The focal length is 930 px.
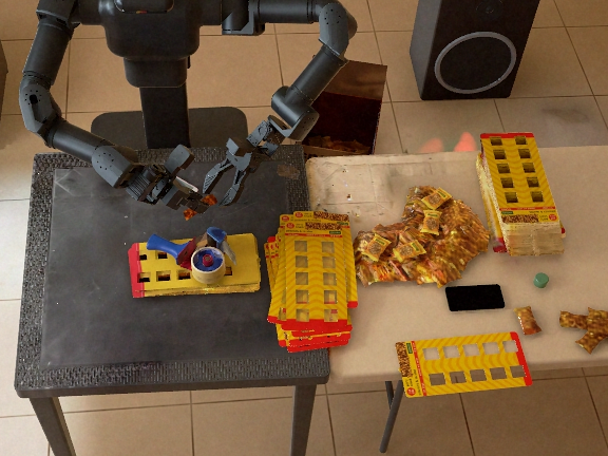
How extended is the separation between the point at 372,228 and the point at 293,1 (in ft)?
2.217

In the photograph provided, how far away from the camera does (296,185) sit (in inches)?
108.38

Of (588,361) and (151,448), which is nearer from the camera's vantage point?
(588,361)

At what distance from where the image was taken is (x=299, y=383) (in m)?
2.396

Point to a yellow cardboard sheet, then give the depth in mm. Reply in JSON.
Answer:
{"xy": [249, 270], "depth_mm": 2521}

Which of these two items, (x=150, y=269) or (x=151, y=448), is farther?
(x=151, y=448)

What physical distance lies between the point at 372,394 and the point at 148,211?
3.460ft

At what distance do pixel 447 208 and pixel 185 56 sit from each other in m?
0.864

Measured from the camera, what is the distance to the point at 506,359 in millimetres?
2449

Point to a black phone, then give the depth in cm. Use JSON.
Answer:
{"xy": [468, 297], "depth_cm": 255.3}

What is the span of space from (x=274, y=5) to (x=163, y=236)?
0.705 m

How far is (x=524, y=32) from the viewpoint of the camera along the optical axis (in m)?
3.794

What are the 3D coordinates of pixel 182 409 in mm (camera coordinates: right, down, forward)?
(-406, 603, 3116)

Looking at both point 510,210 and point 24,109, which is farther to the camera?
point 510,210

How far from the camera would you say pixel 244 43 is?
4.210 metres

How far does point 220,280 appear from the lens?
2.499m

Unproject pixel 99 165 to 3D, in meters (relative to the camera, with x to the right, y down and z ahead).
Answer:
(-0.504, -0.155, 2.308)

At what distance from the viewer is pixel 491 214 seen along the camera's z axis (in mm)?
2730

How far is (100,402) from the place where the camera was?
3112mm
